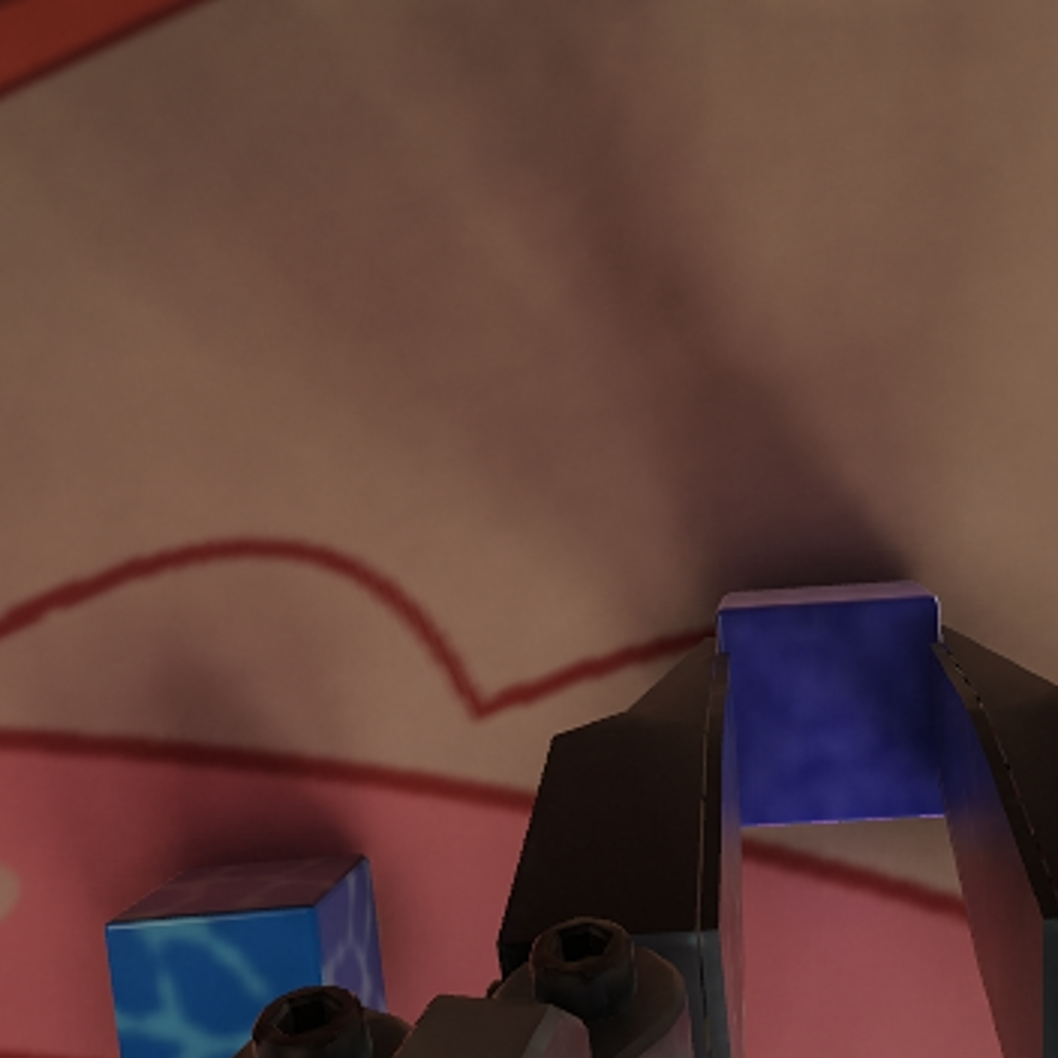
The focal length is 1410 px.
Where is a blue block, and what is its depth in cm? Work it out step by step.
Position in the image: (867, 734)
Endpoints: (825, 586), (838, 820)
Size in the image = √((838 − 825)² + (820 − 586)²) = 234 px
Physical size ≈ 2.2 cm
Distance from the camera = focal length × physical size / size in the image = 1410 × 2.2 / 234 = 13.3 cm
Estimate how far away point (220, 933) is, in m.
0.129
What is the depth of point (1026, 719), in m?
0.099
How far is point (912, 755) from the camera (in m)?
0.125
